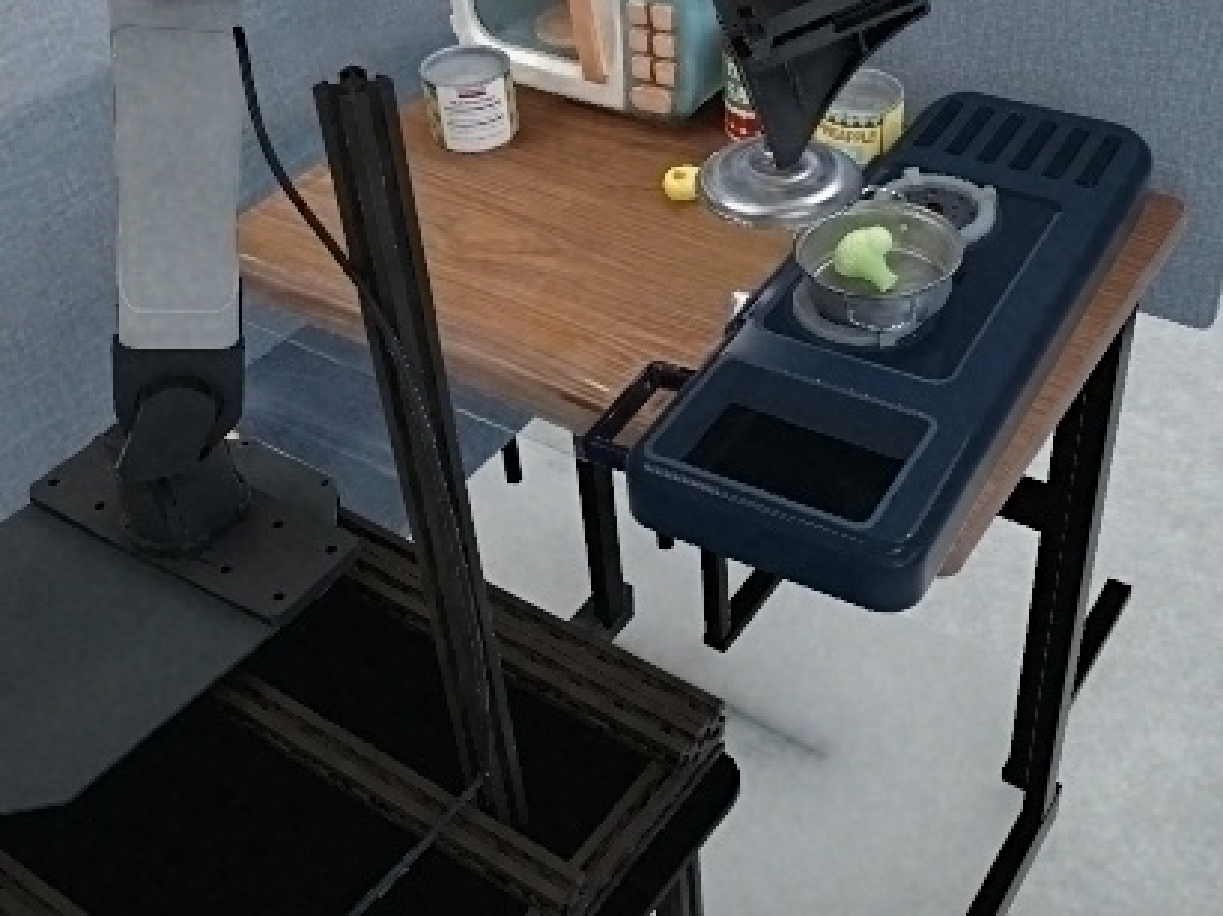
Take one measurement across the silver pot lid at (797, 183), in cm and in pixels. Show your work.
Real span ≈ 9.1 cm
Opposite edges: (695, 183), (862, 183)
Apparent span = 862 - 695 = 167 px
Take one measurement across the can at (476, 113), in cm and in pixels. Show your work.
Real span ≈ 6.3 cm
Opposite edges: (429, 118), (515, 109)
Apparent span = sqrt((515 - 429)^2 + (118 - 109)^2) = 86 px
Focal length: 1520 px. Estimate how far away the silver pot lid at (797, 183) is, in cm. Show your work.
Depth = focal length * real span / apparent span = 1520 * 9.1 / 167 = 82.8 cm
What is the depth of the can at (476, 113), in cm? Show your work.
Depth = focal length * real span / apparent span = 1520 * 6.3 / 86 = 111.3 cm
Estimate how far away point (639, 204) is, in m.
1.072
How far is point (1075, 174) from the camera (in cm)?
101.6
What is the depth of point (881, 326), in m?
0.863
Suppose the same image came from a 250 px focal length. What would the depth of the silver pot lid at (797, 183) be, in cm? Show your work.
Depth = focal length * real span / apparent span = 250 * 9.1 / 167 = 13.6 cm
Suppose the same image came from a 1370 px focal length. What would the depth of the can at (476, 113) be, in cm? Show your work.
Depth = focal length * real span / apparent span = 1370 * 6.3 / 86 = 100.4 cm
